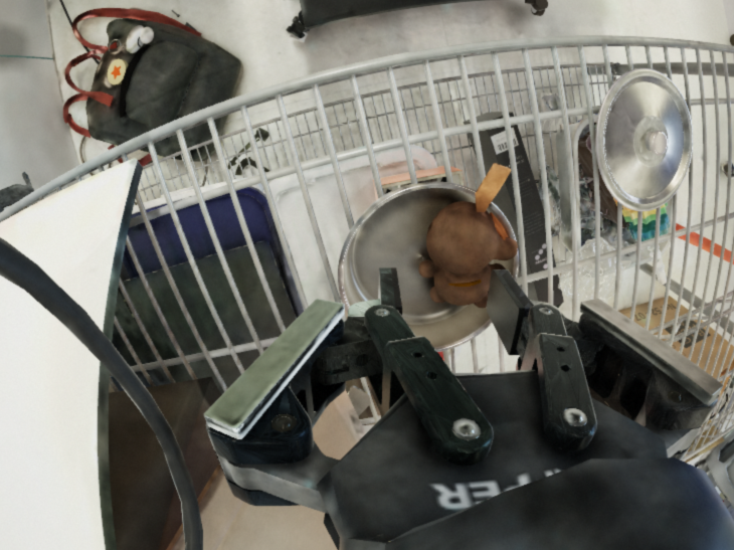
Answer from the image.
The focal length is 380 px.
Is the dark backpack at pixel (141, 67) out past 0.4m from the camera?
Yep.
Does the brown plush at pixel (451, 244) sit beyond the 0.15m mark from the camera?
Yep.
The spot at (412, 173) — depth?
0.204m, roughly.
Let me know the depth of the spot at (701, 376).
Roughly 0.077m from the viewpoint.
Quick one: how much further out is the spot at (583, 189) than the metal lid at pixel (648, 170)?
Looks like 0.531m.
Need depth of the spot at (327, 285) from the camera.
0.700m or so.
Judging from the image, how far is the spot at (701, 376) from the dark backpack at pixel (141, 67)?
The distance is about 0.886m.
